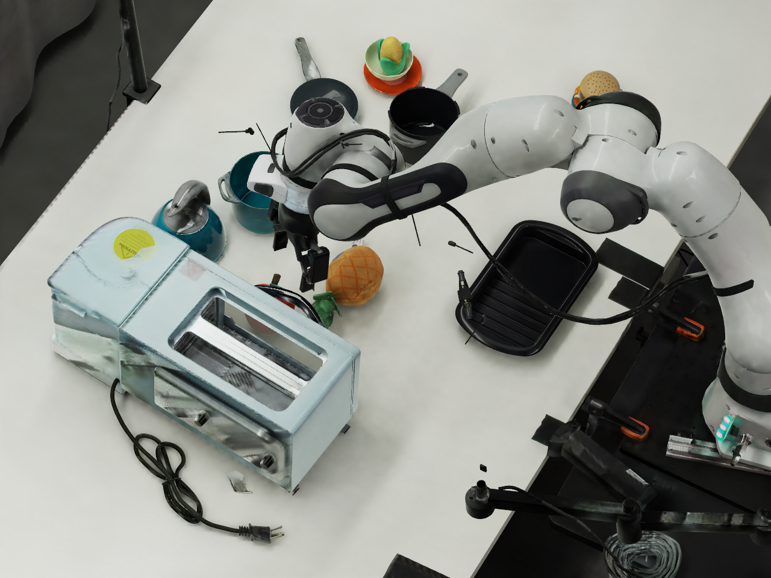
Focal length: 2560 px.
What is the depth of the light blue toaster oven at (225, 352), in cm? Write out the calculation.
True size ≈ 50.1 cm
Endpoints: (65, 259), (351, 426)
Size in the image = √((351 − 65)² + (426 − 259)²) = 331 px
Depth = focal length × true size / size in the image = 2560 × 50.1 / 331 = 387.5 cm
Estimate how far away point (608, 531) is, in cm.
386.2
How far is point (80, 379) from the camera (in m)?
3.98
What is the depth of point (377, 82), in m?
4.31
